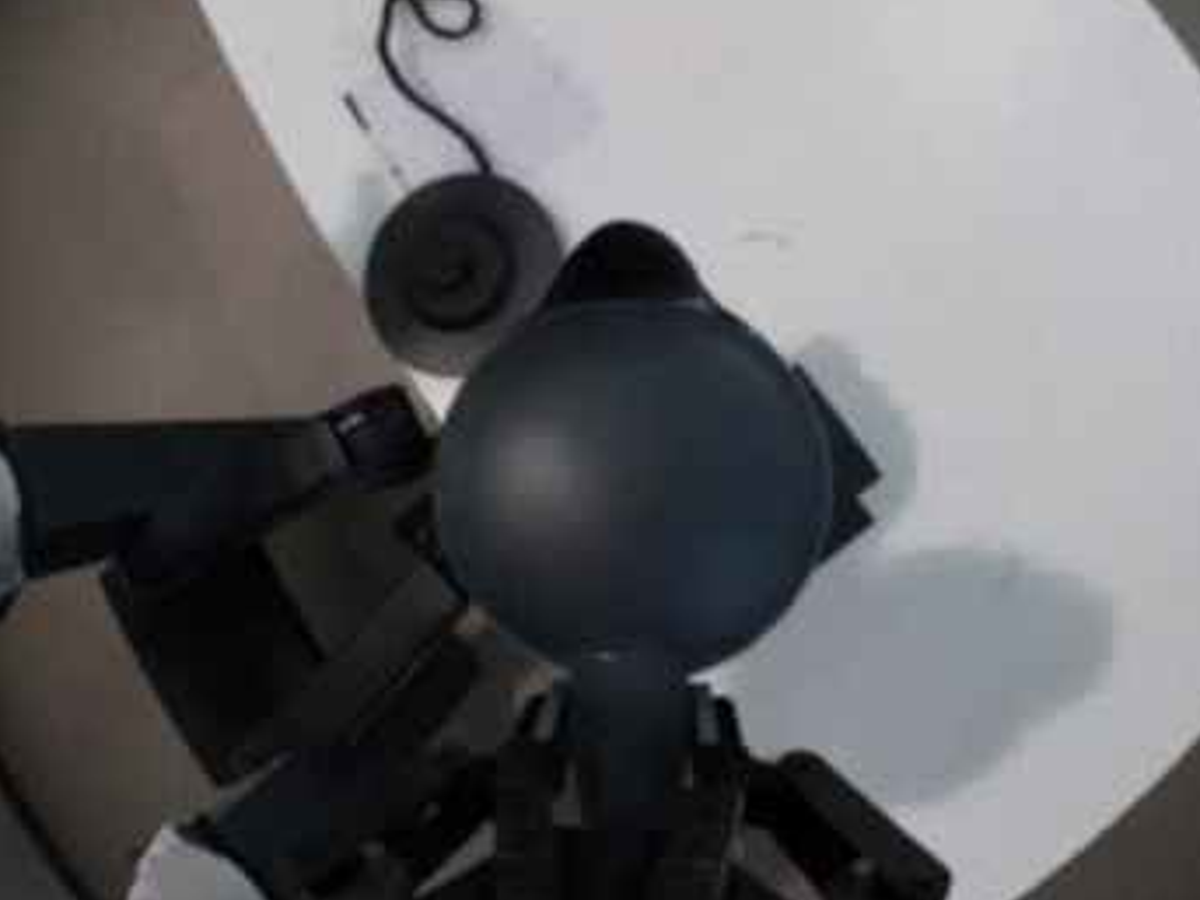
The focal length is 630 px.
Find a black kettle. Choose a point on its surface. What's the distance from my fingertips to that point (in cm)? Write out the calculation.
Where the fingertips would meet: at (631, 715), depth ≈ 18.0 cm
Black kettle: at (613, 562), depth ≈ 15.8 cm
Forward = object depth − fingertip depth = 15.8 − 18.0 = -2.2 cm
Right of the fingertips ≈ -0.3 cm
Down from the fingertips ≈ -5.6 cm
Distance = √(forward² + right² + down²) = √((-2.2)² + (-0.3)² + (-5.6)²) = 6.0 cm
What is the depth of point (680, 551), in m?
0.16
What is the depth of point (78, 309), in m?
1.21
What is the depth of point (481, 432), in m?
0.16
